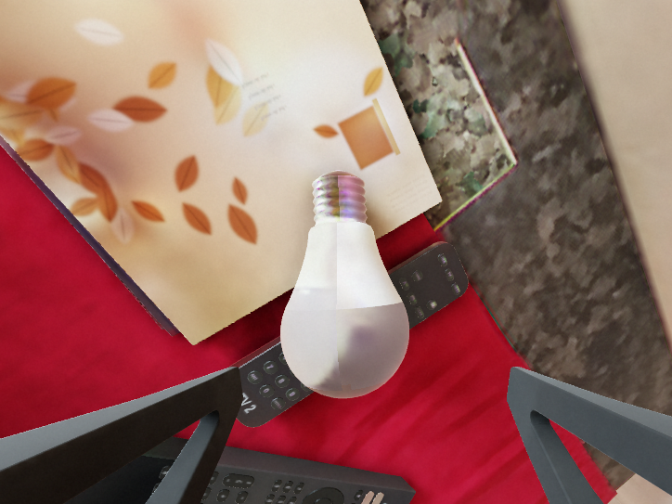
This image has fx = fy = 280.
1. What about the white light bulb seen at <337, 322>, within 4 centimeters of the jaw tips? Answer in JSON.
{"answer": true}
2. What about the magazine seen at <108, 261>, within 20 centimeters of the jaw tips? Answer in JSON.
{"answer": true}
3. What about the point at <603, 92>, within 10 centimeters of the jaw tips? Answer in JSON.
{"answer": false}
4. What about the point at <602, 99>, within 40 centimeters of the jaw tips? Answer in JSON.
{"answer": true}
